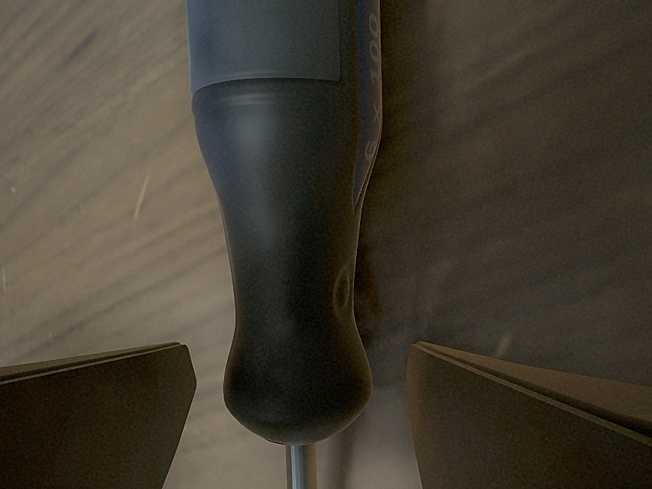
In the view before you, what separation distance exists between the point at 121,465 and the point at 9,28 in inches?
5.71

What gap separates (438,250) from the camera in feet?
0.30

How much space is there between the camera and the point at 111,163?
0.426 ft

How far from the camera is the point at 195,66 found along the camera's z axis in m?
0.07

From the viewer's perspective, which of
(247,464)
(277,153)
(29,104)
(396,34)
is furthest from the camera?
(29,104)

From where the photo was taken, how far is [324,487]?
0.11 meters

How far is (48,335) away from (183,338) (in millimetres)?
55

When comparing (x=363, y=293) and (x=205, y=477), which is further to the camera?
(x=205, y=477)

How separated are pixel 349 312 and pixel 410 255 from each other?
18 millimetres

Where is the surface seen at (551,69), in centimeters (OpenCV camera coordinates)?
(4.0, -3.1, 8.0)

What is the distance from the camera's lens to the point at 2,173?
152 millimetres

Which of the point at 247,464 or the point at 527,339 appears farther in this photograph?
the point at 247,464

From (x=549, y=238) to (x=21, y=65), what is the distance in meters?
0.16

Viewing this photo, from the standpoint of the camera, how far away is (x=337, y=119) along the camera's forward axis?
70 mm

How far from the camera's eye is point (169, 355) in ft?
0.25

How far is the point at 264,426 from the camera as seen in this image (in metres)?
0.08

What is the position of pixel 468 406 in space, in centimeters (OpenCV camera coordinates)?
(1.5, 1.7, 4.9)
